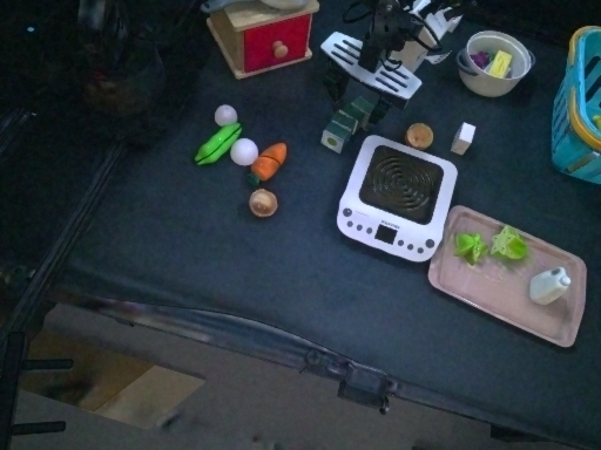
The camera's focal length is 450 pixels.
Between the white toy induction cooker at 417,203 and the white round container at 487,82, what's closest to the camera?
The white toy induction cooker.
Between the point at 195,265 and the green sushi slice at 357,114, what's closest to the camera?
The point at 195,265.
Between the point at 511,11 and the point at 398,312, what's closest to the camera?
The point at 398,312.
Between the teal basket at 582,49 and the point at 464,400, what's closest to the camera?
The point at 464,400.
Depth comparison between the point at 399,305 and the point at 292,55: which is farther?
The point at 292,55.
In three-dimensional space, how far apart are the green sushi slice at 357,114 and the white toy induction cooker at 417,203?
About 178 mm.
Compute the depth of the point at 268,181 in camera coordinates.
About 699 mm.
